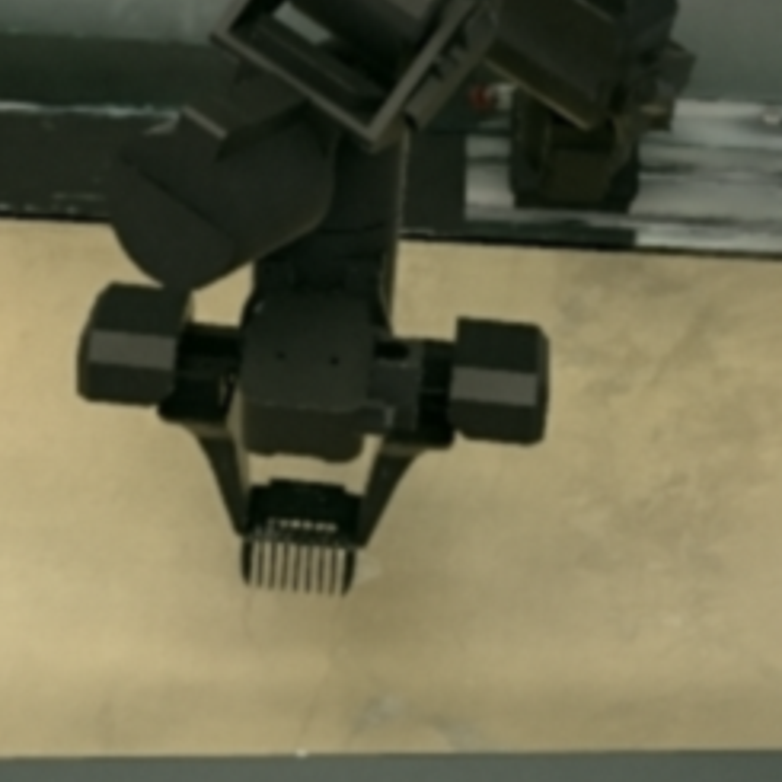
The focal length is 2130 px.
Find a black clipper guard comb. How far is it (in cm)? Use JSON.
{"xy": [317, 499], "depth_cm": 90.8}
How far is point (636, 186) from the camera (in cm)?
106.5
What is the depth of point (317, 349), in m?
0.79
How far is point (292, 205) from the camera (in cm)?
74.9
